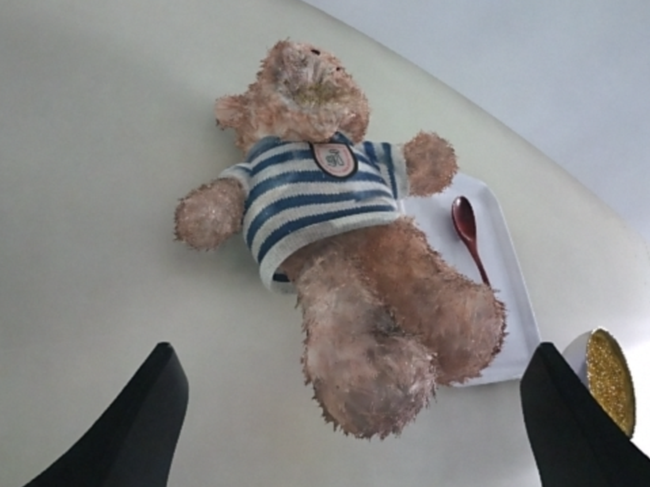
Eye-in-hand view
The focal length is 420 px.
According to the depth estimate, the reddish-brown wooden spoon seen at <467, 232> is 18.2 in from the camera.
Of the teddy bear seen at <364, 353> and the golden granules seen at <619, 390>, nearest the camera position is the teddy bear.
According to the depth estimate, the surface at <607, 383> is 15.9 in from the camera.
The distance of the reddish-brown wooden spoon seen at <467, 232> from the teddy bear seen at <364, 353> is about 12.8 in.
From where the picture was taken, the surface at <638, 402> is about 22.2 in away.
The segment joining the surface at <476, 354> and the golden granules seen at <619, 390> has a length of 14.5 in.
